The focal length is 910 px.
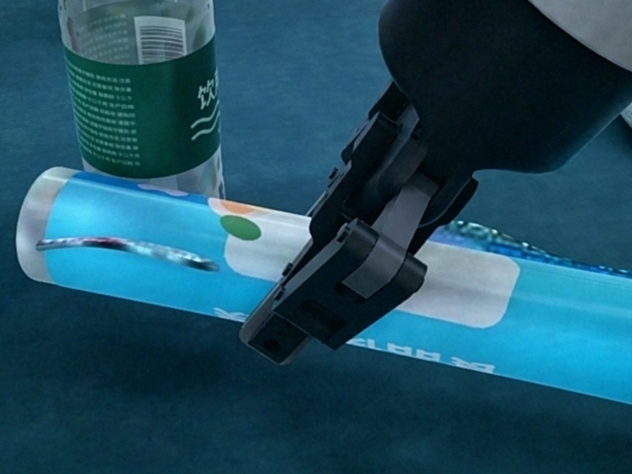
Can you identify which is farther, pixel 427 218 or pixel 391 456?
pixel 391 456

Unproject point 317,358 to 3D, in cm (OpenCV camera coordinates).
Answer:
(0.1, 5.4, 40.2)

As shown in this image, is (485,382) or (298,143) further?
(298,143)

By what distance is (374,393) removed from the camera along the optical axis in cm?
38.7

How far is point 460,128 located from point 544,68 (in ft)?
0.096

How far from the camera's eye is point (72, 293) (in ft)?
1.426

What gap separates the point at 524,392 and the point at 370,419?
68 mm

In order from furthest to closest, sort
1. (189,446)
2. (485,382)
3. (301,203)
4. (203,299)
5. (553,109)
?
(301,203) > (485,382) > (189,446) > (203,299) > (553,109)

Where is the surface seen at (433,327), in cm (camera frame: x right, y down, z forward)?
(4.1, 3.2, 31.9)

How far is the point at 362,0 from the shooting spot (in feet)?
2.335

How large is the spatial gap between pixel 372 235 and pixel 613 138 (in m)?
0.353

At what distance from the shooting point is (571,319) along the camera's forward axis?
0.309 m

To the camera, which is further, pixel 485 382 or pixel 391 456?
pixel 485 382

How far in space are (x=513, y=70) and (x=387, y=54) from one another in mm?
40

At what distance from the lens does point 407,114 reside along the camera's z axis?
0.952 ft

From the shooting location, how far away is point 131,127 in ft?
1.257

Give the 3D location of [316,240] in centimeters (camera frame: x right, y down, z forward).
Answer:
(0.0, 0.1, 29.7)

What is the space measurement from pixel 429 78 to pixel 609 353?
12.3 centimetres

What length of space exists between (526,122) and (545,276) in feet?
0.298

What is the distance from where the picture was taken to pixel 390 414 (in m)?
0.378

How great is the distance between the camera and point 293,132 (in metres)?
0.553

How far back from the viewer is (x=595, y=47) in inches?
8.60

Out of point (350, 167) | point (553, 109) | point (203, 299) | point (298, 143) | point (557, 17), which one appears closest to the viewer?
point (557, 17)
